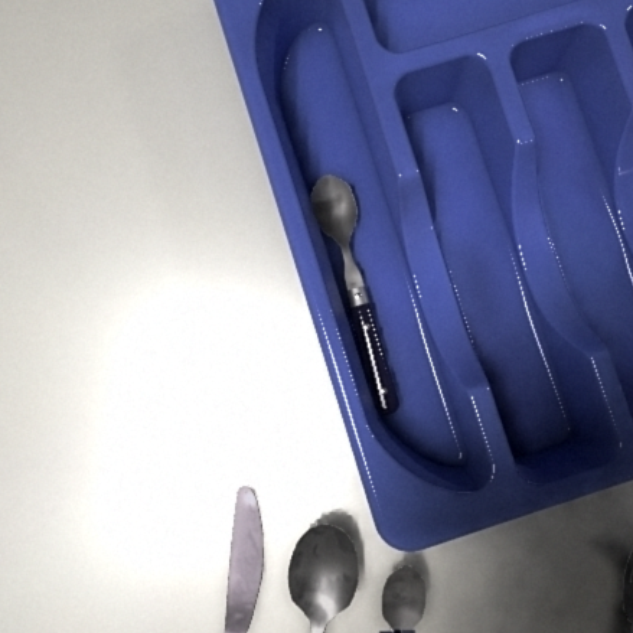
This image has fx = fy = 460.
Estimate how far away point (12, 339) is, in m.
0.284
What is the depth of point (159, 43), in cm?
29.8
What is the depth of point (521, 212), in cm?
27.9
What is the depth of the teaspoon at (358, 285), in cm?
28.0
